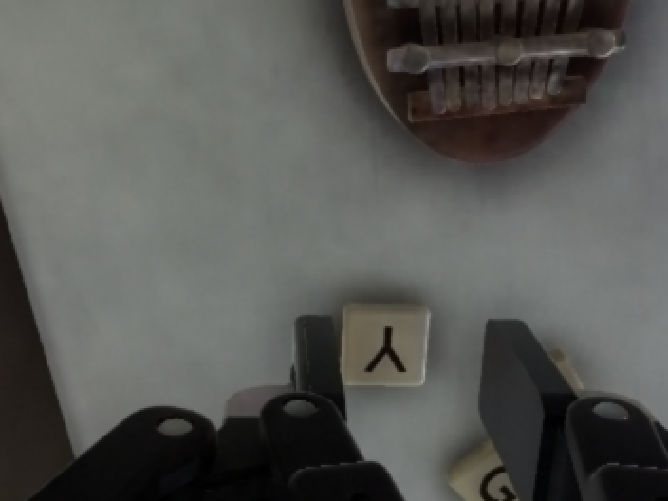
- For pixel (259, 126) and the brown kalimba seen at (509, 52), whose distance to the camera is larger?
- Pixel (259, 126)
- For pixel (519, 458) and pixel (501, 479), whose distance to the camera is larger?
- Pixel (501, 479)
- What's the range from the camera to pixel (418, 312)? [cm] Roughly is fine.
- 19 centimetres
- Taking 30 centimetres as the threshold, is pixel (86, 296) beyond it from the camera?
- No
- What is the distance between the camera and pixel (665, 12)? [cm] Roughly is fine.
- 18 centimetres
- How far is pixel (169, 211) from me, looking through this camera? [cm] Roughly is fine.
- 19 centimetres
